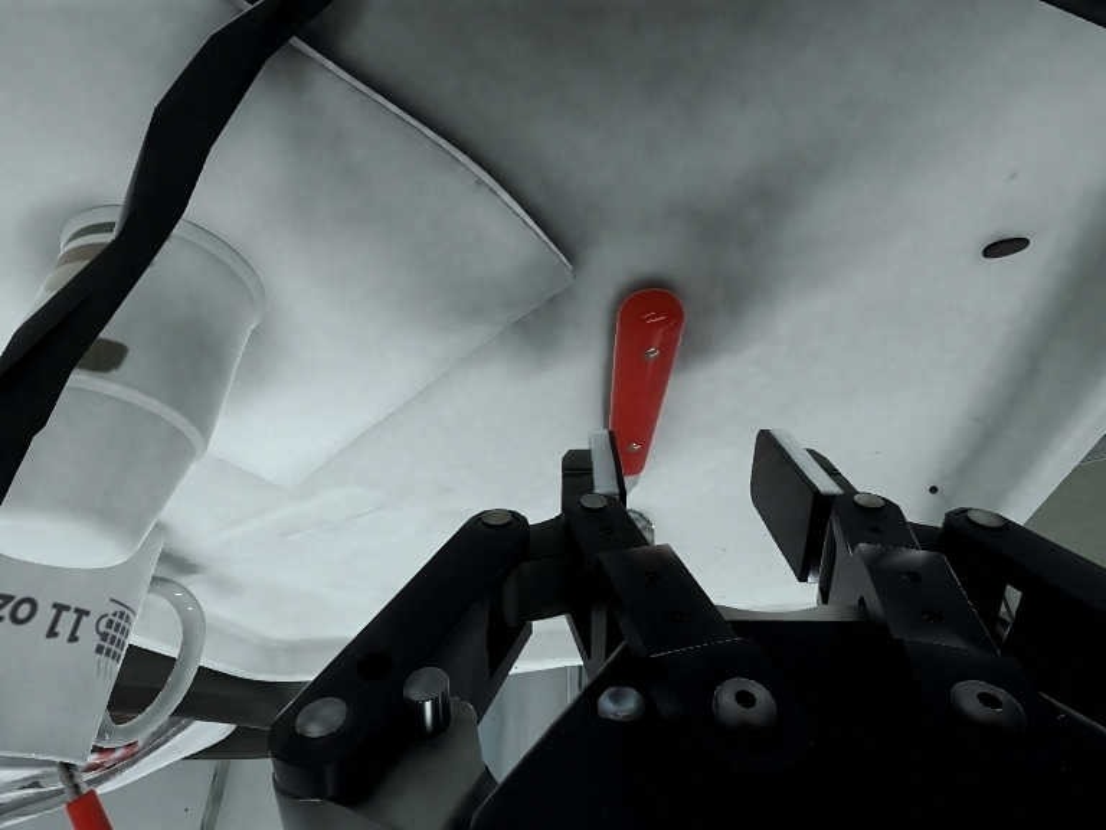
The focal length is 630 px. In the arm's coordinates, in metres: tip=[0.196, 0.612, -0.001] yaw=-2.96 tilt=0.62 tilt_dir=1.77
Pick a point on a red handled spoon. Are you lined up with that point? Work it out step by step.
Red handled spoon: pixel (648, 363)
Spot straight below the gripper: (670, 375)
Error right in the picture: about -0.008 m
Error up in the picture: about 0.011 m
Picture right, in the arm's axes = (cos(yaw), sin(yaw)) = (cos(-2.96), sin(-2.96)) = (-0.984, -0.181)
Picture up, in the arm's axes = (-sin(yaw), cos(yaw)) = (0.181, -0.984)
Move = error right * picture right + error up * picture up = -0.008 * (-0.984, -0.181) + 0.011 * (0.181, -0.984) = (0.010, -0.009) m
Target = tip + move = (0.196, 0.612) + (0.010, -0.009) = (0.206, 0.603) m
Distance to move = sqrt(0.010^2 + (-0.009)^2) = 0.013 m
Lined up (within 0.02 m)? 0.013 < 0.02, so yes
